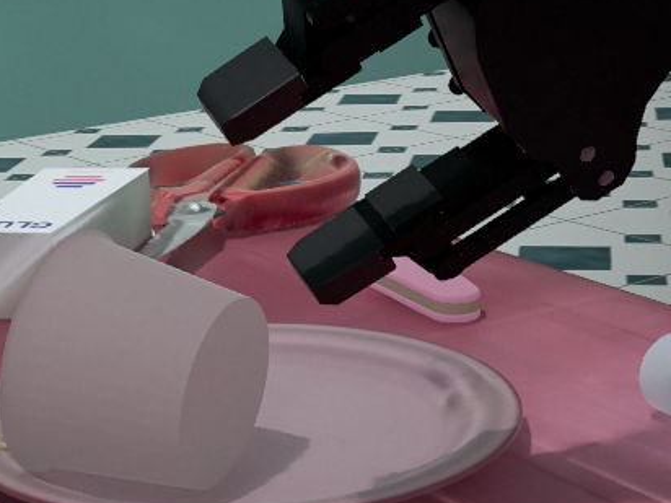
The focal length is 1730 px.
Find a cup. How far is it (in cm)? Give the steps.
Location: (147, 357)
Edge pixels: (116, 476), (152, 258)
Span in pixels = sqrt((152 - 116)^2 + (476 - 258)^2) = 221 px
Actual span: about 5.6 cm
Distance from the camera = focal length * actual span / span in pixels = 1730 * 5.6 / 221 = 43.8 cm
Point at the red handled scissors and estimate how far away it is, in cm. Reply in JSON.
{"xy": [202, 199], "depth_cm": 70.5}
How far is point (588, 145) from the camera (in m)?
0.394
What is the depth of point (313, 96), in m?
0.363
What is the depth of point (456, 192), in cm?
39.6
